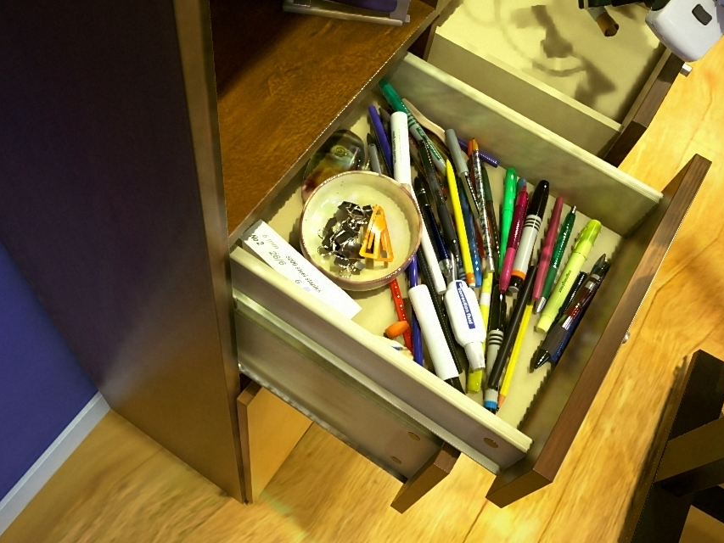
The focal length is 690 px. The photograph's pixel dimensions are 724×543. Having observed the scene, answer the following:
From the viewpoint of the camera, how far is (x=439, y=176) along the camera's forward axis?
2.415 feet

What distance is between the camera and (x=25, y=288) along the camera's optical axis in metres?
1.01

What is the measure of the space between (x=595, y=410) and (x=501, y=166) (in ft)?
3.65

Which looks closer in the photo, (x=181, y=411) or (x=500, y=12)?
(x=500, y=12)

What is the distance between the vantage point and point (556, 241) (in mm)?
717

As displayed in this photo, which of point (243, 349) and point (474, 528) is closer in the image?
point (243, 349)

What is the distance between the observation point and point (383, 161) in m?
0.73

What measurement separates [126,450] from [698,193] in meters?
1.70

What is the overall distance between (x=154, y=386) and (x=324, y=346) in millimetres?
514

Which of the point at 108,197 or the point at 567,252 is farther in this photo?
the point at 567,252

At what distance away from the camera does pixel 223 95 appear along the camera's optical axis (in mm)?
597

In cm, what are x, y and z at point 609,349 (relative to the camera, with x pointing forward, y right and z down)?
(54.4, 19.2, 6.1)

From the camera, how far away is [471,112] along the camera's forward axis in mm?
715

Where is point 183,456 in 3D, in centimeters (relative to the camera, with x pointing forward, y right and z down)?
(142.9, -37.1, 38.4)

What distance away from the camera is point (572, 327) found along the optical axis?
663 millimetres

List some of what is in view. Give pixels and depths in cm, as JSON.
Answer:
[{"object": "magenta pen", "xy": [502, 288], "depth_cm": 64.8}, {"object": "board marker", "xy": [422, 309], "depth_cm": 62.7}, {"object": "black pen", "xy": [448, 232], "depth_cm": 67.7}]

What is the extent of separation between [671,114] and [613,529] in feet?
4.23

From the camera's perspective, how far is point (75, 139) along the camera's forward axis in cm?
48.9
